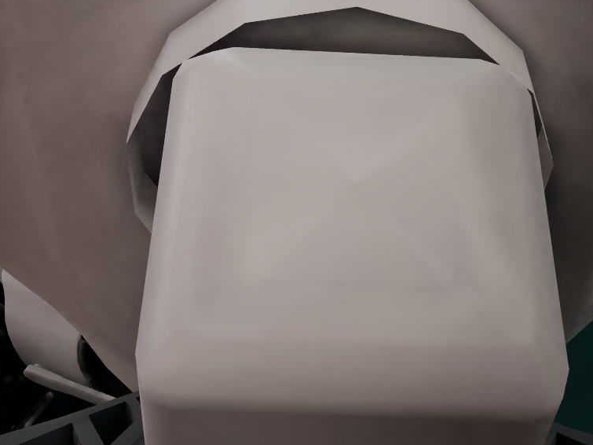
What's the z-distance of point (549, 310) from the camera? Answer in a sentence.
Point (549, 310) appears at a camera distance of 61 mm.
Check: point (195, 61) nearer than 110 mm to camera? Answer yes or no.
yes
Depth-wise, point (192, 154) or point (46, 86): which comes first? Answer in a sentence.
Between point (192, 154) and point (46, 86), the one more in the foreground is point (192, 154).
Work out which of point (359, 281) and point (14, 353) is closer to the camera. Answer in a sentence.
The nearer to the camera, of point (359, 281) and point (14, 353), is point (359, 281).
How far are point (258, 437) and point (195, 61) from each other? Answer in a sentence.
The direct distance between point (258, 437) and point (195, 61) works out to 29 mm.
